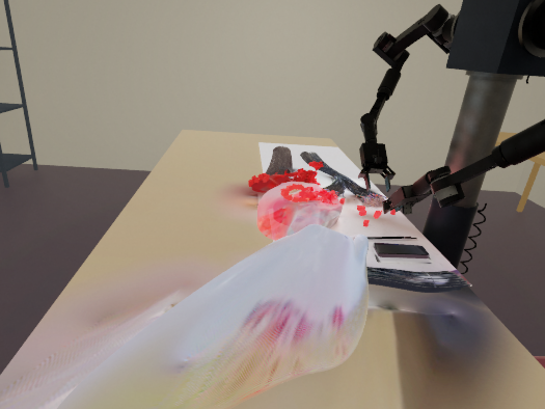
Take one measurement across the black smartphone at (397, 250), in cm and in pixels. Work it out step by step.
Actual size ~ 17.2 cm
Edge pixels: (374, 249), (427, 252)
Apparent size = sqrt((427 - 374)**2 + (252 - 249)**2) = 53 px
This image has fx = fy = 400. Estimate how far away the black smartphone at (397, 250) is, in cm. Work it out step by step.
Distance from the camera = focal length * actual size / apparent size = 400 * 17.2 / 53 = 129.8 cm
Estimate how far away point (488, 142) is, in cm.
133.0
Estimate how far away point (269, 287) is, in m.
0.932
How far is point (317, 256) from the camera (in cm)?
108.1
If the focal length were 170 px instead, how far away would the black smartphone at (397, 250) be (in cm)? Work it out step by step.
Distance from the camera = focal length * actual size / apparent size = 170 * 17.2 / 53 = 55.2 cm
